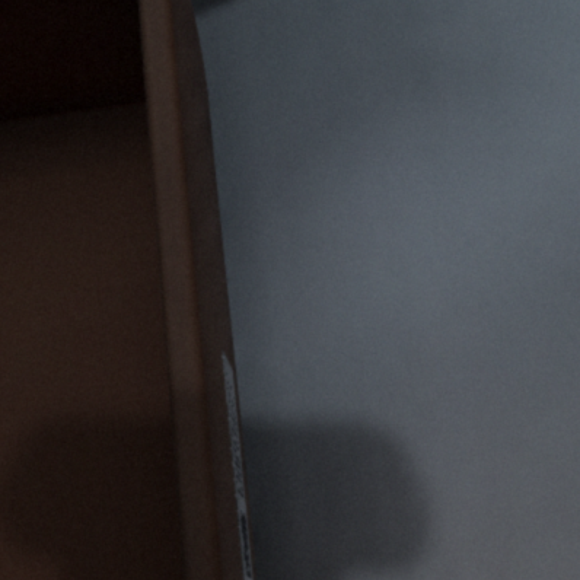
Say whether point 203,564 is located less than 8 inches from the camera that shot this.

Yes.

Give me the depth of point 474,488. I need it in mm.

Approximately 210 millimetres.

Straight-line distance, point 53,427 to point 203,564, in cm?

Approximately 8.1 centimetres.

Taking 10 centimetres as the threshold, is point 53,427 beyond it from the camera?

Yes.

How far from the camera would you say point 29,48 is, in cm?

Approximately 22.5 centimetres.

